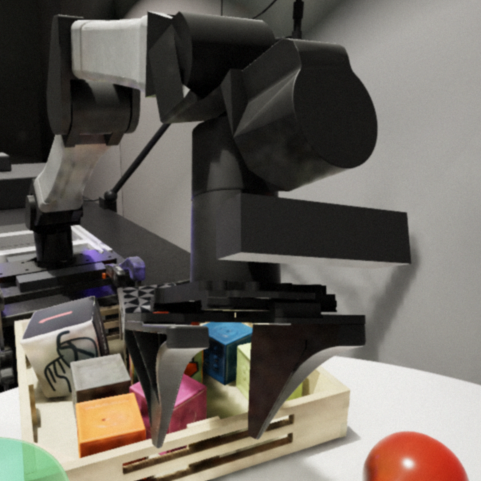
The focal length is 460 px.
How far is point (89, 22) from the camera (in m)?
0.438
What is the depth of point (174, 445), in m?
0.381
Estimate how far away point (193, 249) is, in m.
0.284
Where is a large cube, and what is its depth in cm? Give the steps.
Position in the image: (57, 340)
Edges: (28, 359), (106, 338)
Span in pixels = √((106 - 28)² + (359 - 338)²) = 81 px
Actual span ≈ 9.2 cm
Distance = focal length × actual span / span in pixels = 460 × 9.2 / 81 = 52.2 cm
